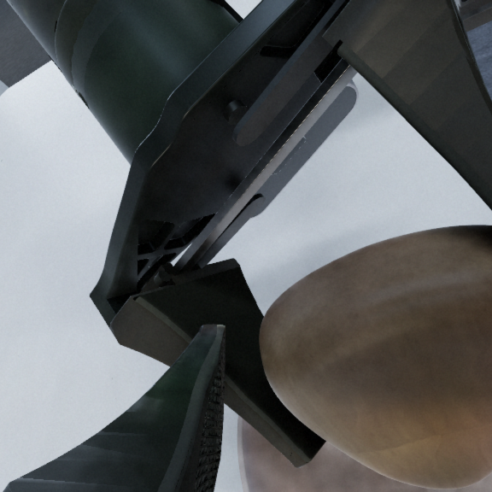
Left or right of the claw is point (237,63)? left
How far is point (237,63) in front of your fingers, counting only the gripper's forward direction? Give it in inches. ~0.5 inches
